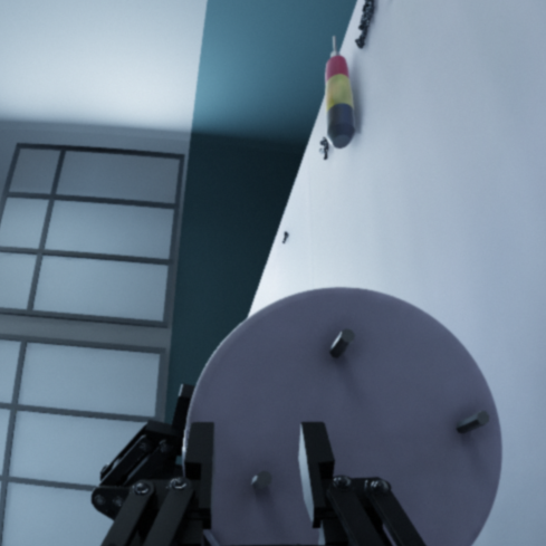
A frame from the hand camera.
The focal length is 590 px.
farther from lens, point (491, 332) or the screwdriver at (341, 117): screwdriver at (341, 117)
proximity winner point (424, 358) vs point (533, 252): point (424, 358)
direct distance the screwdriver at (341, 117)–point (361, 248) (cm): 17.6
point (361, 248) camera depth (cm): 69.2
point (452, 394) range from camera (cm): 26.7
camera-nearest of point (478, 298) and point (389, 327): point (389, 327)
